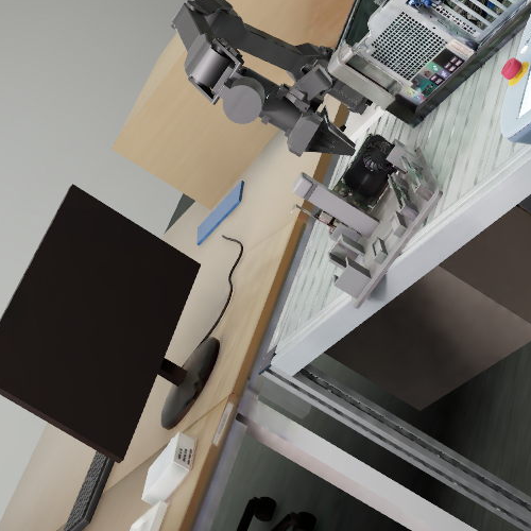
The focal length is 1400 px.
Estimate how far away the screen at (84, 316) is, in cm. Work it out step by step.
Physical span ≈ 42.2 cm
Opposite edges: (20, 279), (203, 386)
Span in pixels = sqrt((203 - 20)^2 + (386 - 279)^2) = 212 px
Distance = focal length * physical span / span in pixels = 1400 * 42.2 / 212 = 278.7 cm
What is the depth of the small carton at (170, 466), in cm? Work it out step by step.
Physical span ≈ 14.2 cm
Opposite edges: (143, 501), (193, 439)
Span in pixels = sqrt((193 - 143)^2 + (501 - 439)^2) = 80 px
Distance = focal length * physical span / span in pixels = 1400 * 14.2 / 80 = 248.5 cm
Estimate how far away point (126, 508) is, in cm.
279.2
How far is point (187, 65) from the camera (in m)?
2.097
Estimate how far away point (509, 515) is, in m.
2.320
